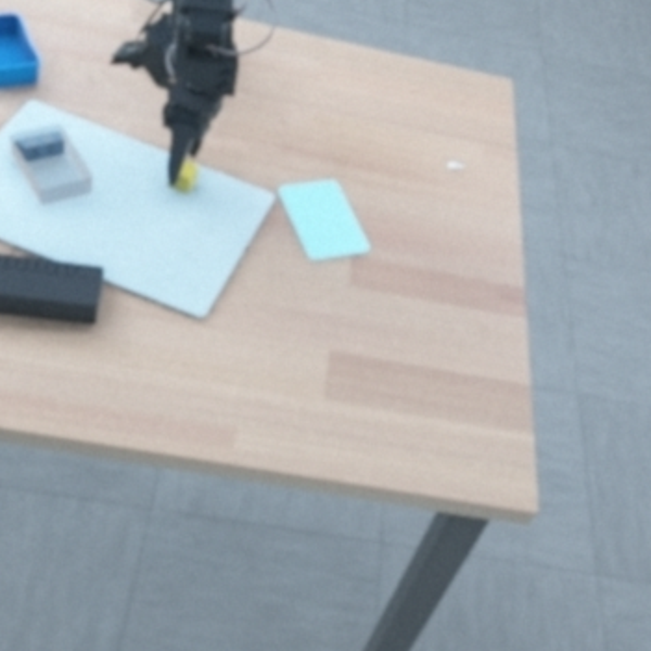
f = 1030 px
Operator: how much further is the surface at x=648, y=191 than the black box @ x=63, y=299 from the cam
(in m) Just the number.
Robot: 1.513
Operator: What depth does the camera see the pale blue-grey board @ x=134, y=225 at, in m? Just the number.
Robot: 1.074
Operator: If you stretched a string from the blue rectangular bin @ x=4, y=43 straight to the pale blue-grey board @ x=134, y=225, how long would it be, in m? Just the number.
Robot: 0.320
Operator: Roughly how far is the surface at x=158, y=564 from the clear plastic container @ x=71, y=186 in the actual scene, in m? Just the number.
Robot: 0.789
